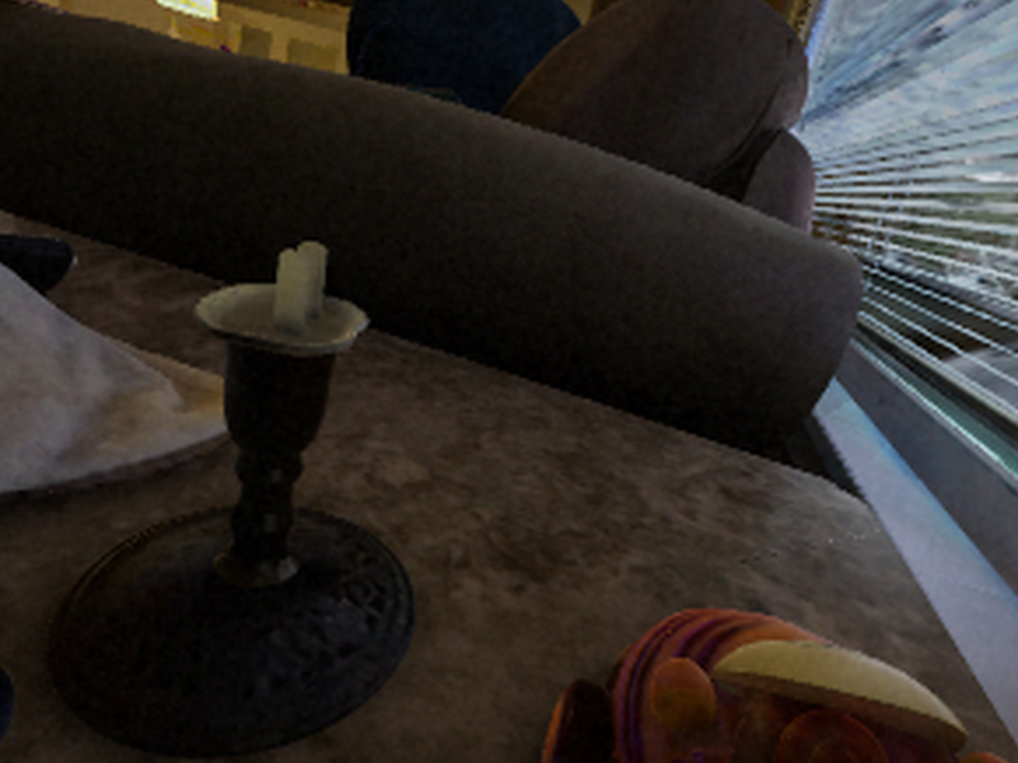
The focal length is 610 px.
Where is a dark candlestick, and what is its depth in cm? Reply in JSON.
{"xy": [162, 663], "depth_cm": 14.6}
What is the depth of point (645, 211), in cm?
40.6
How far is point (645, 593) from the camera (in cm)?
23.1
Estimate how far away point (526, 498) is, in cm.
27.1
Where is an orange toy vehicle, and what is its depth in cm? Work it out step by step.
Location: (718, 712)
Edges: (545, 743), (964, 743)
Size in pixels = 964 − 545 = 419 px
True size ≈ 8.4 cm
Distance = focal length × true size / size in pixels = 610 × 8.4 / 419 = 12.2 cm
